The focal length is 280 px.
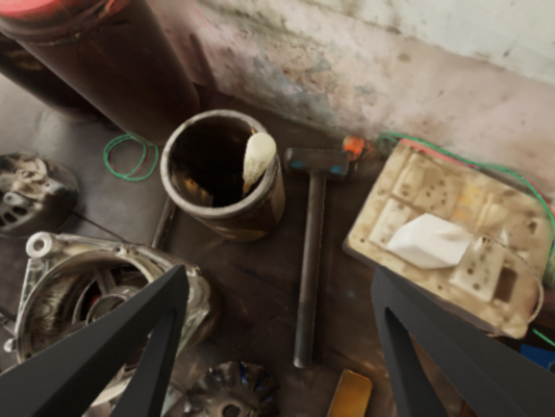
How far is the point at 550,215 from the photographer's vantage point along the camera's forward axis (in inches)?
12.12

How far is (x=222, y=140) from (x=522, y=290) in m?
0.373

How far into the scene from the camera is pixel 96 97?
0.331 m

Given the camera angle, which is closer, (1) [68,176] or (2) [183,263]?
(2) [183,263]

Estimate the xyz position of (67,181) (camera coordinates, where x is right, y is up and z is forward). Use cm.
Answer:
(-30.1, 3.8, 41.4)

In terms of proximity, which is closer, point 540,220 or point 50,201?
point 540,220

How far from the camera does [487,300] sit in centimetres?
30.0

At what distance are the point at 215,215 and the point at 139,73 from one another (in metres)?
0.193

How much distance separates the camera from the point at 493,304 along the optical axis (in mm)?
298

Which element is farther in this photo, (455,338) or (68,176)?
(68,176)

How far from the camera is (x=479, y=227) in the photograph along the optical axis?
1.046 ft

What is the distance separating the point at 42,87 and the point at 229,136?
279 mm

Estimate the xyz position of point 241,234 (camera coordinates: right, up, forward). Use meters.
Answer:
(-0.043, -0.031, 0.344)

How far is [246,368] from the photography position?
32.5 cm

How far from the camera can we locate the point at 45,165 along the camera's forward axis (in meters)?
0.393

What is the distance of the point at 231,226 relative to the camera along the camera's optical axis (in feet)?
0.991

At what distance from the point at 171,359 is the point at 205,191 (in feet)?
1.002
